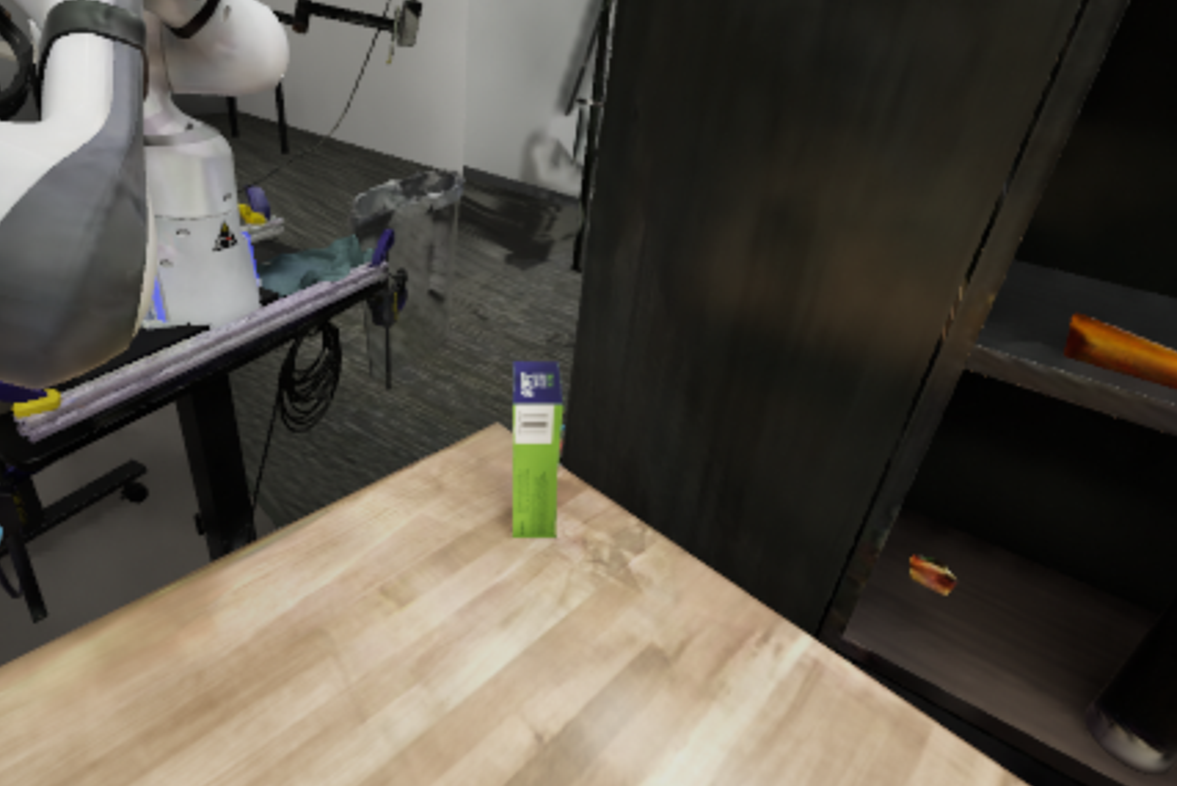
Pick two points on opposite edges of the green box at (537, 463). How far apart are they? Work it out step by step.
True size ~ 14.1 cm
Edge pixels: (537, 361), (537, 537)
Size in the image = 537 - 361 = 176 px
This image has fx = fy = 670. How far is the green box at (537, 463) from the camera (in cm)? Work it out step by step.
Distance = focal length * true size / size in the image = 670 * 14.1 / 176 = 53.7 cm
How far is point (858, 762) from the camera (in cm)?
39.5
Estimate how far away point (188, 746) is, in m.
0.38
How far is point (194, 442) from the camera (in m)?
1.02
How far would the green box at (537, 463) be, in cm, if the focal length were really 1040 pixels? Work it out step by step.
Distance = focal length * true size / size in the image = 1040 * 14.1 / 176 = 83.3 cm
